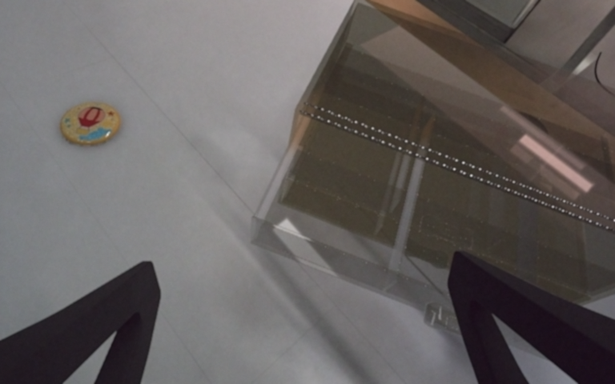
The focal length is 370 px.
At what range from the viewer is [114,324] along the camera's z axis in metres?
0.087

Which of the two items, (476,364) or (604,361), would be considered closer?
(604,361)

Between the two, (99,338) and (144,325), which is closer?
(99,338)

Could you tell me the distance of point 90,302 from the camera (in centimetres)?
8.1

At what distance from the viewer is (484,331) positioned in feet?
0.328

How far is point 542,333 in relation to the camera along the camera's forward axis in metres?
0.074

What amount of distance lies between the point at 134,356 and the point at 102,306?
0.076ft

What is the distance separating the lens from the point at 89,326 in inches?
3.04

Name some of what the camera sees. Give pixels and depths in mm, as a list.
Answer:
- round yellow badge [82, 125]: 293 mm

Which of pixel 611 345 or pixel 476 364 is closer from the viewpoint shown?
pixel 611 345

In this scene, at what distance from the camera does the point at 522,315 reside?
0.080m

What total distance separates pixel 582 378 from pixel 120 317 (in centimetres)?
9.6

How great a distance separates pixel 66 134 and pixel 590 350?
332 millimetres

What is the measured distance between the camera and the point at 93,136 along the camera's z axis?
29.0cm

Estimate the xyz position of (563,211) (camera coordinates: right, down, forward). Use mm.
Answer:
(136, 10, 199)

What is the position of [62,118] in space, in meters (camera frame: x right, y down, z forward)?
(-0.194, -0.059, 0.296)

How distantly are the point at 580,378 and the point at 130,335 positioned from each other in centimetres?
10.0

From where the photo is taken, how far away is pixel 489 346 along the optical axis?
3.84 inches
